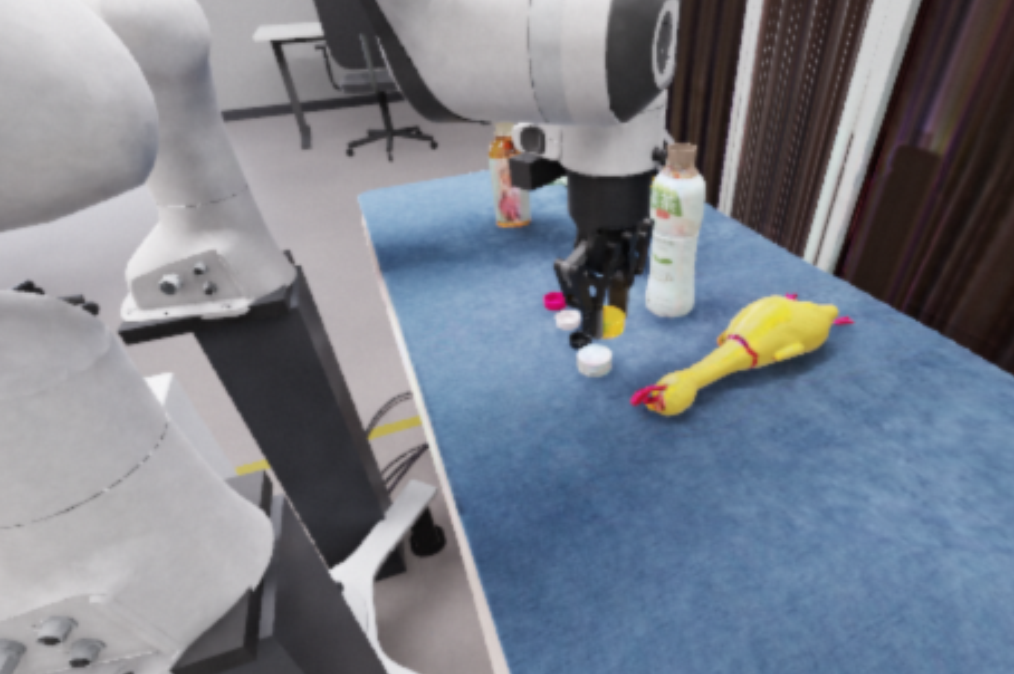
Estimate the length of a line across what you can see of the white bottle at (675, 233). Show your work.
Real size ≈ 21.2 cm
Edge pixels: (672, 316), (680, 143)
Apparent size = √((680 - 672)² + (316 - 143)²) = 173 px
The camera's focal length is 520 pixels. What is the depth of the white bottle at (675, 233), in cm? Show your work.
Distance from the camera = focal length · real size / apparent size = 520 · 21.2 / 173 = 63.7 cm
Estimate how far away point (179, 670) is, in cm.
35.5
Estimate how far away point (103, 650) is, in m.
0.347
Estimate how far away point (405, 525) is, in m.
1.070
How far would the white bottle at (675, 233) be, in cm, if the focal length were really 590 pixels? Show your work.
Distance from the camera = focal length · real size / apparent size = 590 · 21.2 / 173 = 72.3 cm
